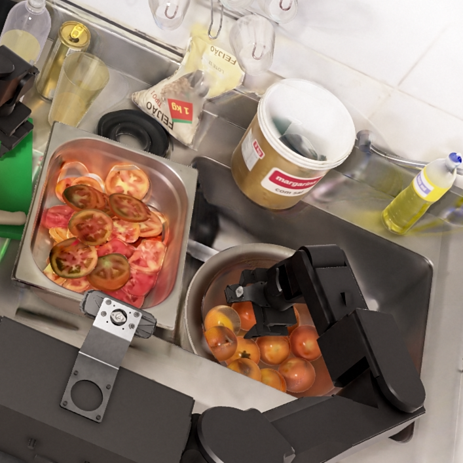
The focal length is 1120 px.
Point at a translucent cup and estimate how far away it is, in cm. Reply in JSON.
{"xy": [70, 96], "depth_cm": 189.6}
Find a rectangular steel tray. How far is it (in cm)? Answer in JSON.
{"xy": [171, 188], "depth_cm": 191.4}
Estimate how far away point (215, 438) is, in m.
1.349
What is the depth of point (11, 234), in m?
1.826
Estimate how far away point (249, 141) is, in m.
1.997
